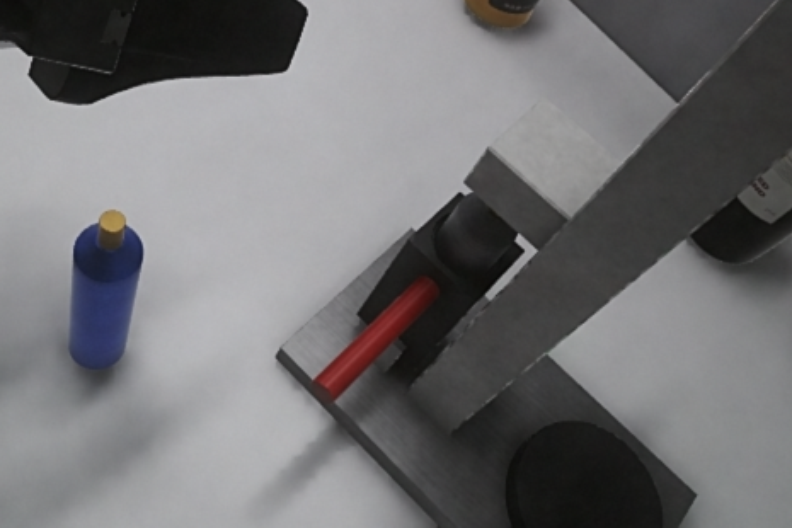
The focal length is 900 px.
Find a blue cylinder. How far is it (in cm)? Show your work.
Pixel: (99, 276)
Edges: (71, 286), (136, 292)
Apparent size = √((136 − 71)² + (292 − 286)²) = 65 px
True size ≈ 2.6 cm
Distance = focal length × true size / apparent size = 900 × 2.6 / 65 = 36.0 cm
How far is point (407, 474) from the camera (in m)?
0.434
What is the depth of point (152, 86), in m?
0.539
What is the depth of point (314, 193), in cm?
52.7
